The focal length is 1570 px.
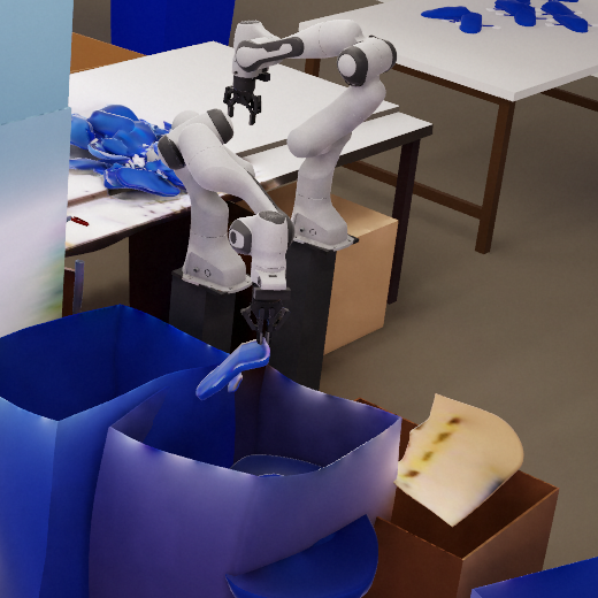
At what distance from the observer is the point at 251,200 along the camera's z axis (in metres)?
4.140

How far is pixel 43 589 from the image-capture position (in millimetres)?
4066

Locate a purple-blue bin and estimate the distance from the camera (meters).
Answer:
(184, 531), 3.942 meters

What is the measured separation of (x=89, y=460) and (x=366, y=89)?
1480 millimetres

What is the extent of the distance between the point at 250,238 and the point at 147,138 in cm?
173.7

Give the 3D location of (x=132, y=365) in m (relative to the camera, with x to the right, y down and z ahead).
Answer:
(-0.485, 0.193, 4.570)

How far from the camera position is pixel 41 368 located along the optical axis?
4.382 metres

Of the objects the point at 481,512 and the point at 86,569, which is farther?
the point at 481,512

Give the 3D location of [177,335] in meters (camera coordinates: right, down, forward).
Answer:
(-0.342, 0.102, 4.414)

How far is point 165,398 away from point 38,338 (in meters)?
0.441

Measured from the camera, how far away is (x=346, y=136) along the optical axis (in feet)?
16.373

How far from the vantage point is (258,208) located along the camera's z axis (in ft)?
13.549

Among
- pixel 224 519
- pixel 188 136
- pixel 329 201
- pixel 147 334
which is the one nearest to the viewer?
pixel 224 519

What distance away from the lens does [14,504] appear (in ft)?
13.117

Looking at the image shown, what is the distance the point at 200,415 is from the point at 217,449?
0.448 ft

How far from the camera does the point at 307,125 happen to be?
4873 millimetres

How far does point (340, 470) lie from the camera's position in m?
3.981

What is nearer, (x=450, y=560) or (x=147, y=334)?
(x=450, y=560)
